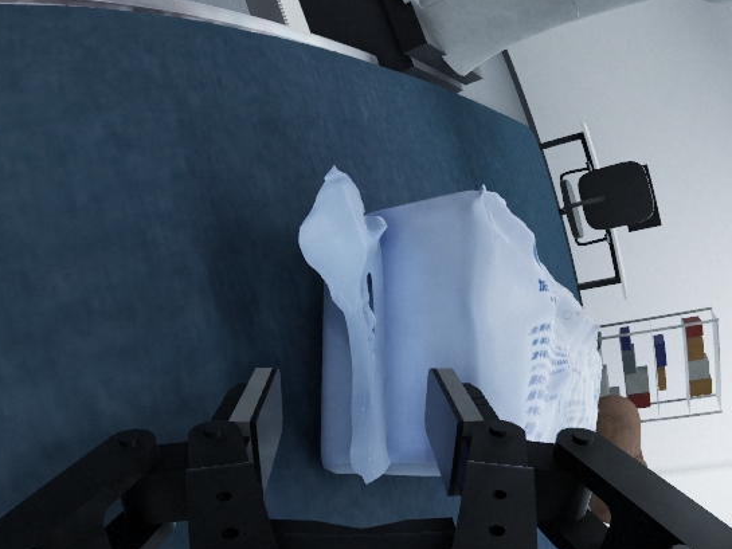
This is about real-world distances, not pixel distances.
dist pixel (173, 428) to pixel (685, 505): 14.6 centimeters
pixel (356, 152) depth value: 27.4 centimeters
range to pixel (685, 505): 6.3 centimeters
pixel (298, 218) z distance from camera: 21.7 centimeters
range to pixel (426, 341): 16.6 centimeters
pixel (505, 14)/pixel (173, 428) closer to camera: pixel (173, 428)
